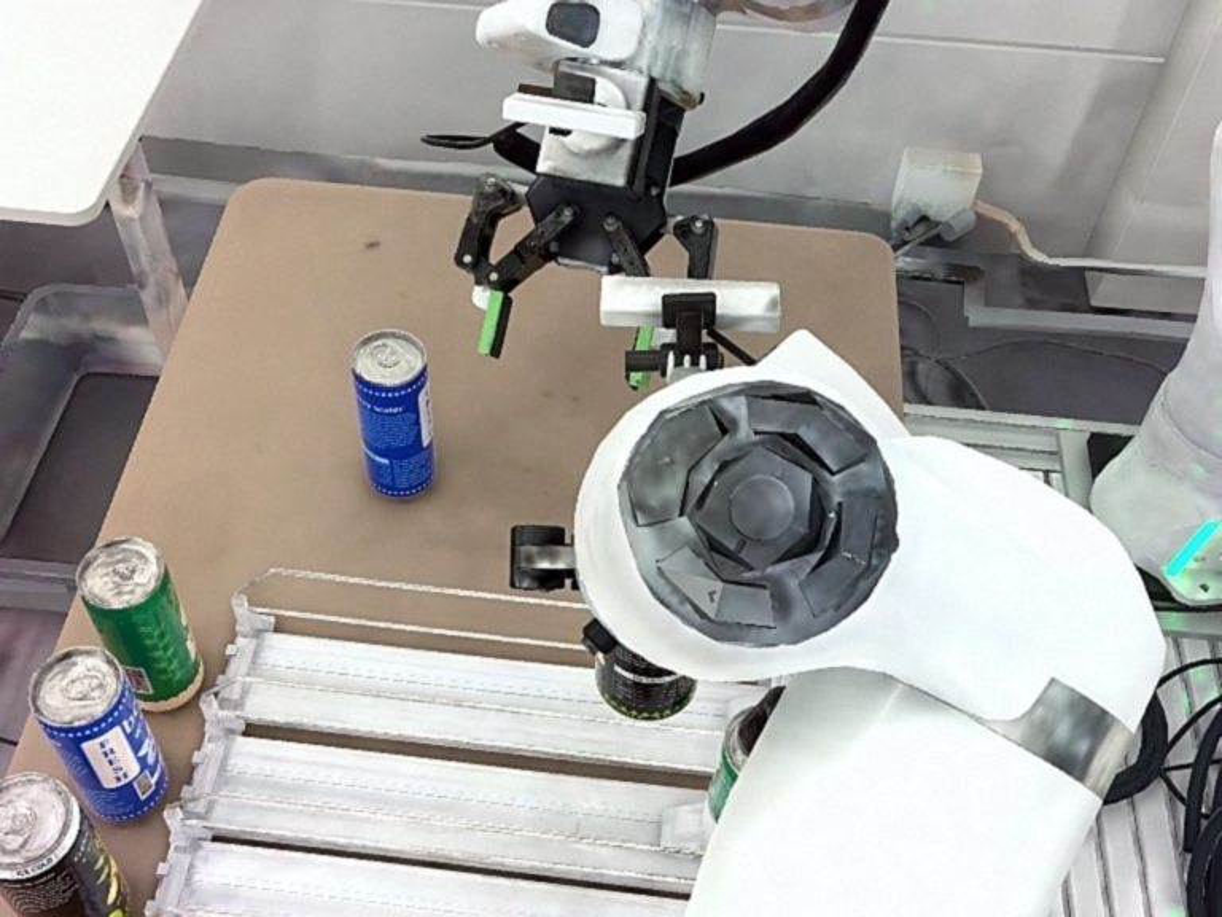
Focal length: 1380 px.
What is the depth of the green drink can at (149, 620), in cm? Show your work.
Physical size ≈ 5.1 cm
Opposite edges: (102, 641), (181, 606)
Size in the image = √((181 - 102)² + (641 - 606)²) = 86 px
Depth = focal length × physical size / size in the image = 1380 × 5.1 / 86 = 81.8 cm
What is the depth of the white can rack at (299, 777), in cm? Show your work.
Physical size ≈ 33.1 cm
Opposite edges: (203, 741), (711, 799)
Size in the image = √((711 - 203)² + (799 - 741)²) = 511 px
Depth = focal length × physical size / size in the image = 1380 × 33.1 / 511 = 89.4 cm
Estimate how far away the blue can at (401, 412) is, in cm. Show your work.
Physical size ≈ 5.1 cm
Opposite edges: (358, 418), (430, 409)
Size in the image = √((430 - 358)² + (418 - 409)²) = 73 px
Depth = focal length × physical size / size in the image = 1380 × 5.1 / 73 = 96.4 cm
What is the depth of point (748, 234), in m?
1.24
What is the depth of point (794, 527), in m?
0.34
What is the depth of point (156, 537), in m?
1.00
